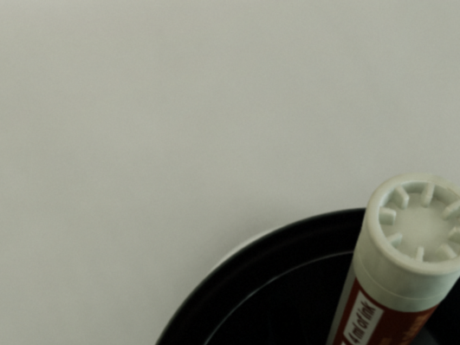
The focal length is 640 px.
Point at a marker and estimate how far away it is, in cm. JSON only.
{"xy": [431, 246], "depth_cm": 10.7}
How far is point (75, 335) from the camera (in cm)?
22.1
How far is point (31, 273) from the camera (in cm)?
22.3
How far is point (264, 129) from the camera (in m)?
0.226
